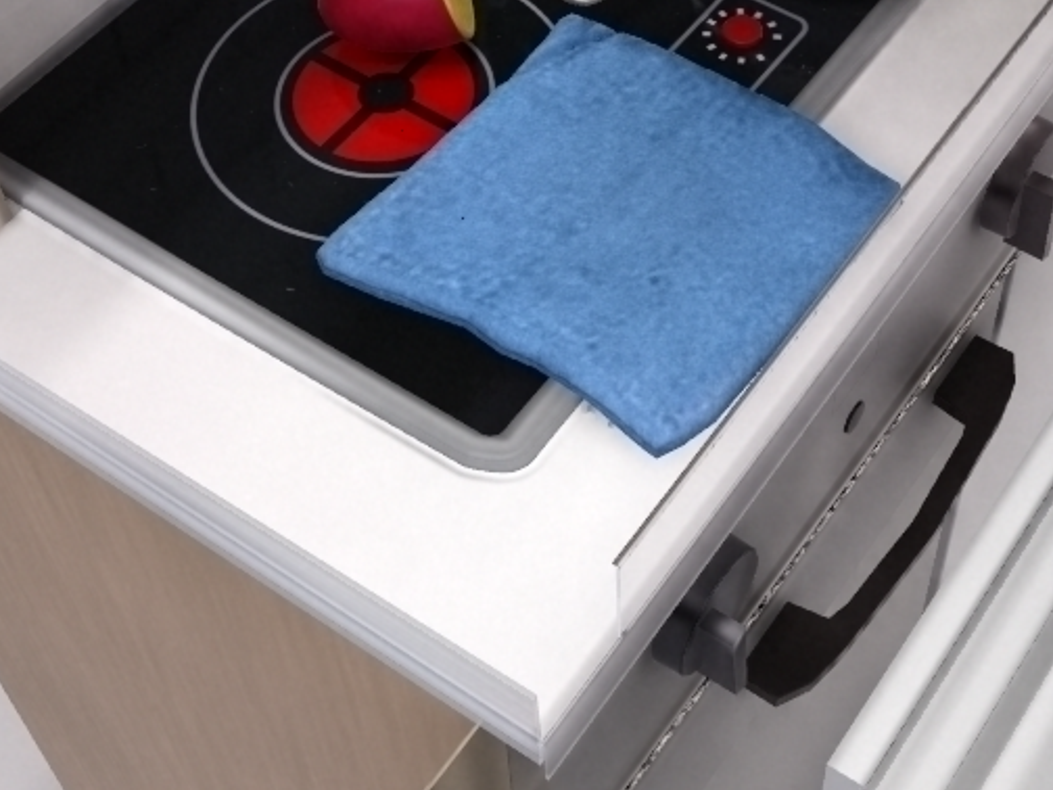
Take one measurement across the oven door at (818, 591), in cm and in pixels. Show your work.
Physical size ≈ 3.3 cm
Endpoints: (789, 570), (866, 626)
Size in the image = √((866 - 789)² + (626 - 570)²) = 95 px
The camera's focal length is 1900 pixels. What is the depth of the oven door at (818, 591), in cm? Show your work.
Depth = focal length · physical size / size in the image = 1900 · 3.3 / 95 = 66.0 cm
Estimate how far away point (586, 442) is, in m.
0.470
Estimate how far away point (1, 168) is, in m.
0.522
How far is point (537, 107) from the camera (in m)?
0.525
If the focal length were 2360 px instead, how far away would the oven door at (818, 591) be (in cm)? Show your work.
Depth = focal length · physical size / size in the image = 2360 · 3.3 / 95 = 82.0 cm
